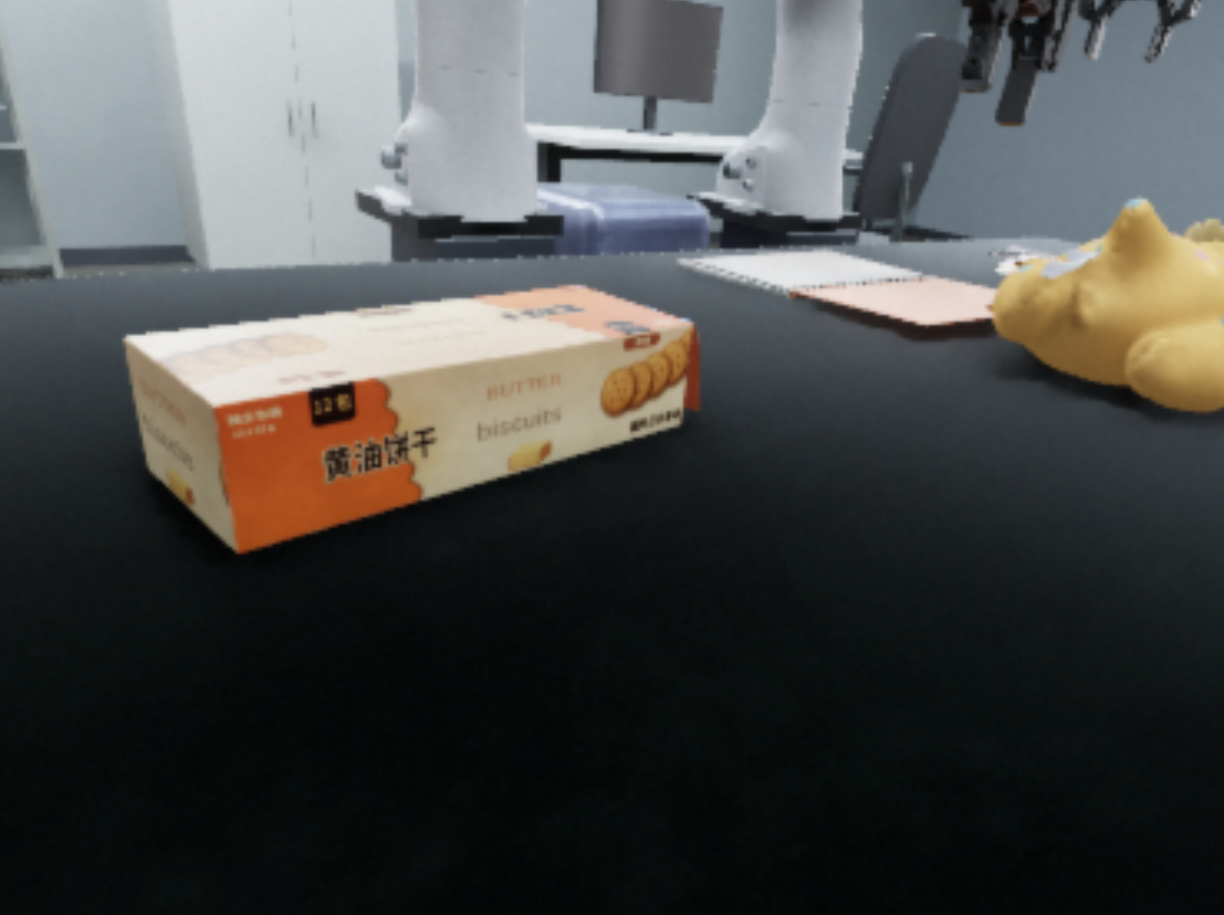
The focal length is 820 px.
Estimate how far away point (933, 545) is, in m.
0.321
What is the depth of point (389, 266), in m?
0.699
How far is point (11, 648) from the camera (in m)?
0.223
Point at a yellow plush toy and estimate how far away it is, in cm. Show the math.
Pixel: (1096, 293)
Opposite edges: (1113, 384), (1166, 229)
Apparent size = √((1166 - 1113)² + (384 - 229)²) = 164 px
True size ≈ 9.7 cm
Distance = focal length × true size / apparent size = 820 × 9.7 / 164 = 48.5 cm
